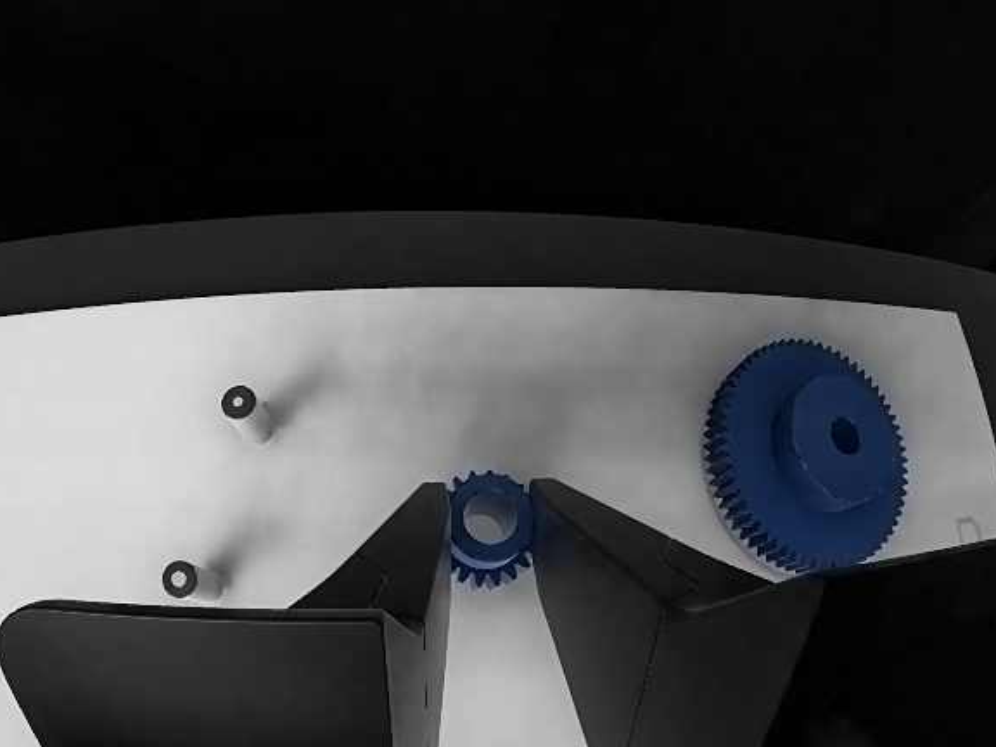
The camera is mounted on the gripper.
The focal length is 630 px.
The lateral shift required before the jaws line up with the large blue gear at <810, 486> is 8.0cm right.
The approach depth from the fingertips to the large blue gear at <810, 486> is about 1.3cm.
